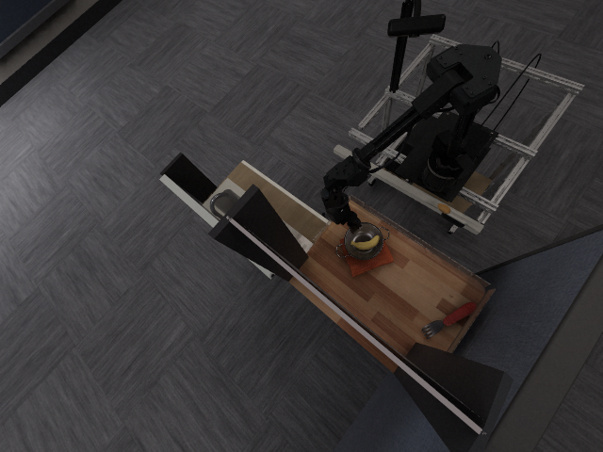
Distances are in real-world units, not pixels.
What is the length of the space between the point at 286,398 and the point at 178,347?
0.59 metres

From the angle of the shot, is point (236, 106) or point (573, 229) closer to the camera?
point (573, 229)

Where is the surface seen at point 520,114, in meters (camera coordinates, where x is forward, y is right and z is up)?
(1.388, 1.144, 0.583)

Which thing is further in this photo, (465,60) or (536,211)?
(536,211)

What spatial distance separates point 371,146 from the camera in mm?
471

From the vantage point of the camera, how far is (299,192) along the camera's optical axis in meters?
1.48

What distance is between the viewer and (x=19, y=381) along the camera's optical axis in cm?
142.0

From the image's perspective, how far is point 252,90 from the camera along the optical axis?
180.2 cm

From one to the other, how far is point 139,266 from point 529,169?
2099mm

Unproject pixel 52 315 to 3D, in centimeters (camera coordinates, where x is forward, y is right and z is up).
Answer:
(151.6, -142.2, -51.3)

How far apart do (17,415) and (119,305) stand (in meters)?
0.71

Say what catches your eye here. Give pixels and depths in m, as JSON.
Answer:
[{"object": "silver wok", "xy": [369, 229], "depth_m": 0.705}, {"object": "fork", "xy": [461, 314], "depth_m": 0.604}, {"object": "white cabinet", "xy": [264, 176], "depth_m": 0.984}]

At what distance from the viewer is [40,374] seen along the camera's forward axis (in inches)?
55.56

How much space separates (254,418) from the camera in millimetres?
1156

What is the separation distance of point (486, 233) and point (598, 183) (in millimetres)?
547

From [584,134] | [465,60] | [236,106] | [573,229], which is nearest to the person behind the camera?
[465,60]

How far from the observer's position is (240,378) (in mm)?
1221

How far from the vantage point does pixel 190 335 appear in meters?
1.33
